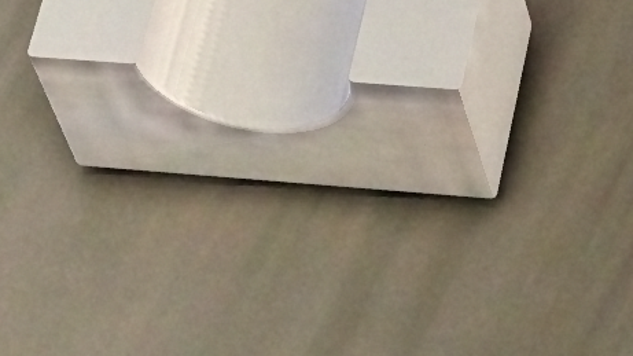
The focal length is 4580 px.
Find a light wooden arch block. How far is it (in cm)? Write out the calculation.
Position in the image: (247, 91)
Opposite edges: (37, 16), (525, 56)
Size in pixels = √((525 − 37)² + (56 − 16)²) = 490 px
Real size ≈ 6.8 cm
Distance from the camera = focal length × real size / size in pixels = 4580 × 6.8 / 490 = 63.6 cm
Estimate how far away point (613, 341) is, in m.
0.617
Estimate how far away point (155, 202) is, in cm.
65.0
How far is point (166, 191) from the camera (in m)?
0.651
